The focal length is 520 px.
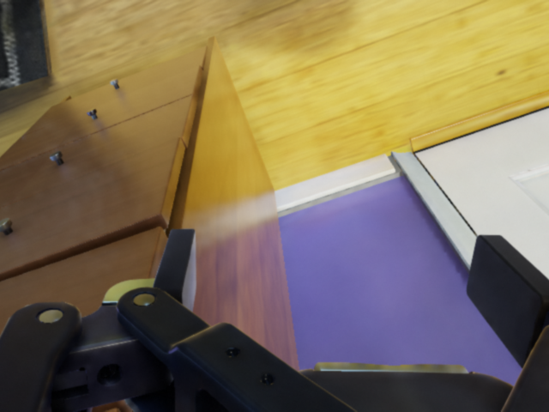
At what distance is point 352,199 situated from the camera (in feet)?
3.876

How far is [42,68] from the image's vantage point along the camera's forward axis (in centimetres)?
108.7

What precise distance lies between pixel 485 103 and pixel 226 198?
81.8 cm

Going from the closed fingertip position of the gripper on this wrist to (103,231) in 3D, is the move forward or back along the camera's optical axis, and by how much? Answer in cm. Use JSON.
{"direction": "forward", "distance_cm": 25.0}

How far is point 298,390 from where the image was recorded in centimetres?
8.2

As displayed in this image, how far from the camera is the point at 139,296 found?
0.367 ft

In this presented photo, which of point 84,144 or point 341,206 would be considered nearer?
point 84,144

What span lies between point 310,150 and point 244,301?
0.733 metres

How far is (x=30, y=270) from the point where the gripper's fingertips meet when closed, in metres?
0.343

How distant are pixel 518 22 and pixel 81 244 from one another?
1.081 meters

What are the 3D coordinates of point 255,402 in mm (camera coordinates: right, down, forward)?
(-3, 30, 79)

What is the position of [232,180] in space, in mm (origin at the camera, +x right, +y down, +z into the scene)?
(-61, -37, 752)

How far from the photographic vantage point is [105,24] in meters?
1.083

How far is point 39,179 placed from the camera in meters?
0.636

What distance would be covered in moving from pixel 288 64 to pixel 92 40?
42.7cm

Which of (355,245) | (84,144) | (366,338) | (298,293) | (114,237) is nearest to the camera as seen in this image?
(114,237)

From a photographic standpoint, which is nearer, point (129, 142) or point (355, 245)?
point (129, 142)

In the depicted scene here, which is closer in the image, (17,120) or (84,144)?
(84,144)

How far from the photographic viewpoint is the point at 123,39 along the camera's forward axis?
43.28 inches

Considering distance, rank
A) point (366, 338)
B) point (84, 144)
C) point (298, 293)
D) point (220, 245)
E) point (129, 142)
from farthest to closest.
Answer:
1. point (298, 293)
2. point (366, 338)
3. point (84, 144)
4. point (129, 142)
5. point (220, 245)

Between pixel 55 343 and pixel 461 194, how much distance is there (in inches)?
41.15

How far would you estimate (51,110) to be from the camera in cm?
102.8

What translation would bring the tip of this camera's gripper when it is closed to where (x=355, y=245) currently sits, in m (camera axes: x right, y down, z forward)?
(0.142, 0.067, 0.857)

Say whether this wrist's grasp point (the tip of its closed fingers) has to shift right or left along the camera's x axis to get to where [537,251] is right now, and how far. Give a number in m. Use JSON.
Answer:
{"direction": "right", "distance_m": 0.407}

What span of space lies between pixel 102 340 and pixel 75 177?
1.714ft

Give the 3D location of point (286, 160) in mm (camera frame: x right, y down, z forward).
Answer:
(30, -111, 1259)

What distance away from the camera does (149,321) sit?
104 millimetres
